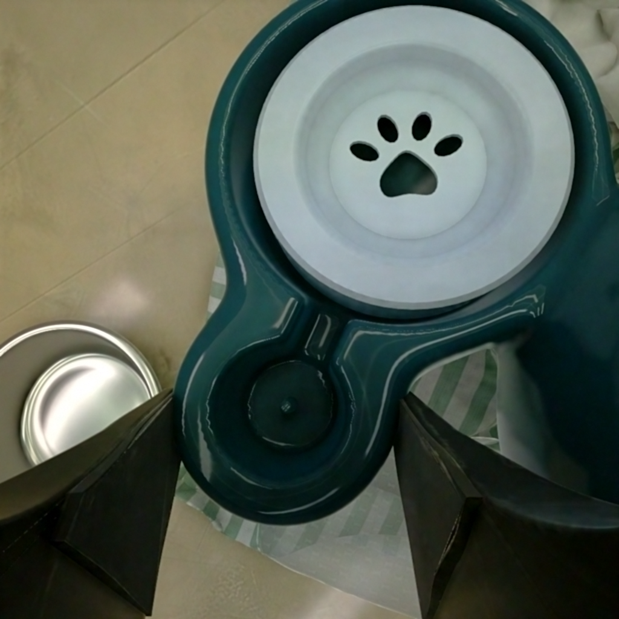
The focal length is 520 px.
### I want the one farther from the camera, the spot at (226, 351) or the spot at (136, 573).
Of the spot at (226, 351) and the spot at (136, 573), the more remote from the camera is the spot at (226, 351).

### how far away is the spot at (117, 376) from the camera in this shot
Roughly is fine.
In this image, the depth of the spot at (117, 376) is roughly 13in.

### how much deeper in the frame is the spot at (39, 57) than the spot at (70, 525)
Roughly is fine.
Seen from the camera, the spot at (39, 57) lies further off than the spot at (70, 525) by about 11in.

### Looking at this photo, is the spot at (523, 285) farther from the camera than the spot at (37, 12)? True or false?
false

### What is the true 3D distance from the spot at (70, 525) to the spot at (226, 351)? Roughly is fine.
The vector from the spot at (70, 525) to the spot at (226, 351) has a length of 3in.

